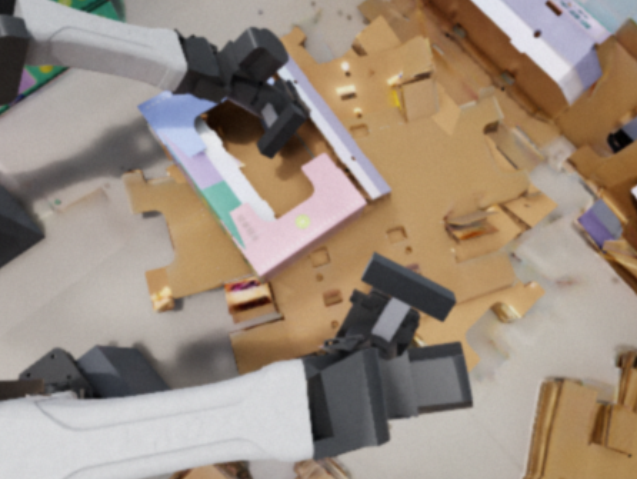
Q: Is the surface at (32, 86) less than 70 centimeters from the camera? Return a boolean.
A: False
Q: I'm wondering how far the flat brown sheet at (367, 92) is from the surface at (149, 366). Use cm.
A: 74.9 centimeters
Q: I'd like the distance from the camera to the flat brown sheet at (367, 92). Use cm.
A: 99.2 centimeters
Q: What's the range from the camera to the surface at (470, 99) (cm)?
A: 106.2 centimeters
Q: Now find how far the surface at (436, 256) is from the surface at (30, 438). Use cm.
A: 78.2 centimeters
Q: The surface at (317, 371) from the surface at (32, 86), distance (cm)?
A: 101.8 centimeters
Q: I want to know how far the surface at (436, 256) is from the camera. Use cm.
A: 89.8 centimeters
